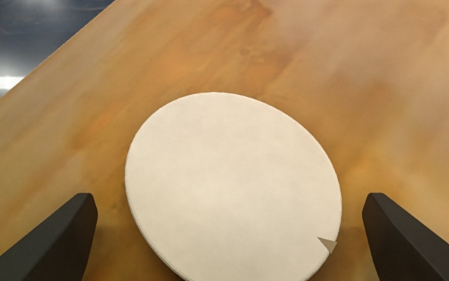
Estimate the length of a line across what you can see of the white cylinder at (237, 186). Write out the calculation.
Real size ≈ 6.1 cm
Endpoints: (125, 186), (339, 186)
Apparent size = 339 - 125 = 214 px
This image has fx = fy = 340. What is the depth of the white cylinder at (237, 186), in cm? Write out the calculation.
Depth = focal length × real size / apparent size = 340 × 6.1 / 214 = 9.7 cm
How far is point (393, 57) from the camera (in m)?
0.14
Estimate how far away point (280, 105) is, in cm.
12.8
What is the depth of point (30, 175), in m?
0.12
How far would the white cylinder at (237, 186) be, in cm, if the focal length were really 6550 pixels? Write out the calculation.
Depth = focal length × real size / apparent size = 6550 × 6.1 / 214 = 186.7 cm
